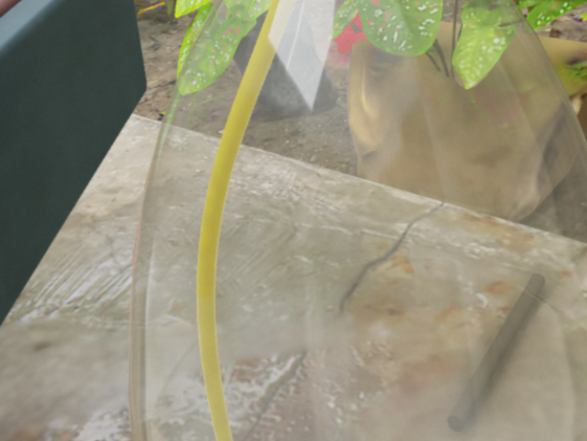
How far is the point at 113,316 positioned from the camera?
0.594 meters

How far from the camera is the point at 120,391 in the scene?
1.758 ft

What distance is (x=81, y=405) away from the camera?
0.530 metres

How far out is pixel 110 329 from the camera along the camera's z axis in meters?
0.584

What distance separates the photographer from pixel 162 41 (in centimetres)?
133.7

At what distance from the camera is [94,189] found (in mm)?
736
